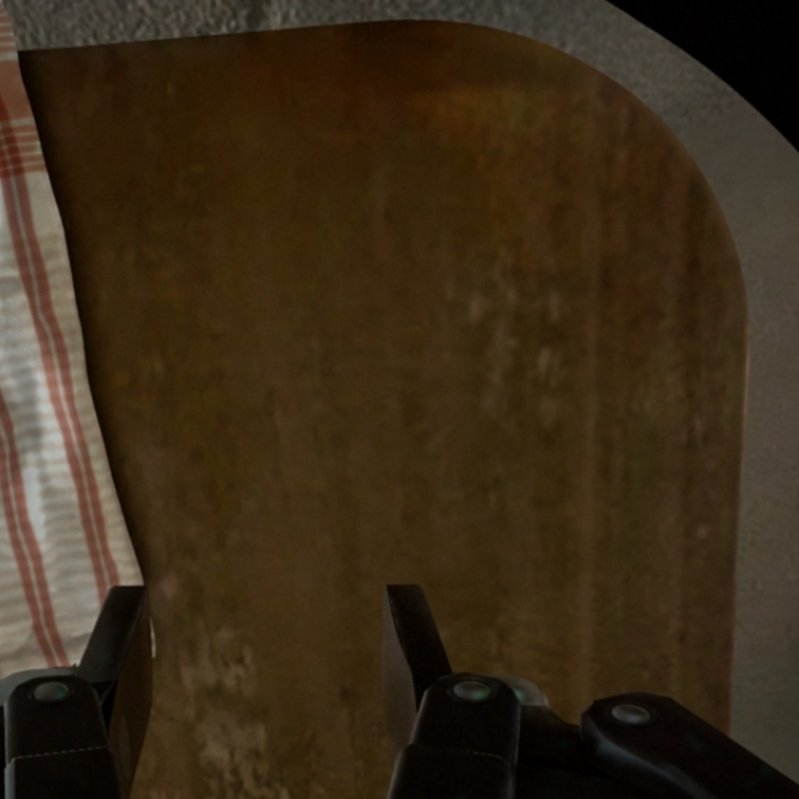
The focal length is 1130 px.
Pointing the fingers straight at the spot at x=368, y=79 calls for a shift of 34 millimeters right and 105 millimeters up.
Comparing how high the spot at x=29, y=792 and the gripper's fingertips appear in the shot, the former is lower.
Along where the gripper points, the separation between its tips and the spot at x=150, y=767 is 273 millimeters.
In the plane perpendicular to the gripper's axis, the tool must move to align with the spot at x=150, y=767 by 55 millimeters left and 184 millimeters down.
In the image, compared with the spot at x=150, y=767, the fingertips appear higher.
